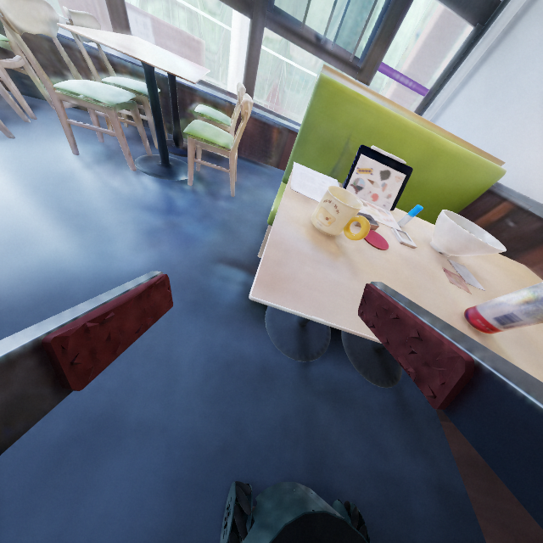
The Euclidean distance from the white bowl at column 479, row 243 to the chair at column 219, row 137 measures 182.9cm.
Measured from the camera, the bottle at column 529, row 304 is 29.7cm away.
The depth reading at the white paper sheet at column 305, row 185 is 58.4cm.
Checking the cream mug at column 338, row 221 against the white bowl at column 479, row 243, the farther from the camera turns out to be the white bowl.
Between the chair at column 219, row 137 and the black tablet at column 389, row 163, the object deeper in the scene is the chair.
